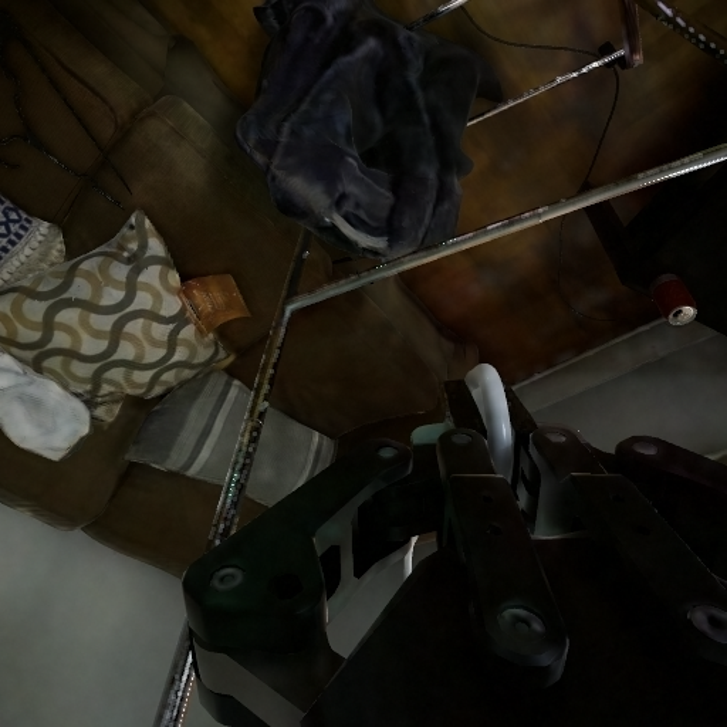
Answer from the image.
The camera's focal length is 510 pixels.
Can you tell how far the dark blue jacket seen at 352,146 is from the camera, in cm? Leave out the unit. 86.2
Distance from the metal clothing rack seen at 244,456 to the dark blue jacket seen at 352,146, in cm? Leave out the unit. 55.5
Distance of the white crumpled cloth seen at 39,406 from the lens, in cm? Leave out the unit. 119.4
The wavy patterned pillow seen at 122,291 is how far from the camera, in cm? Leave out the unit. 113.5
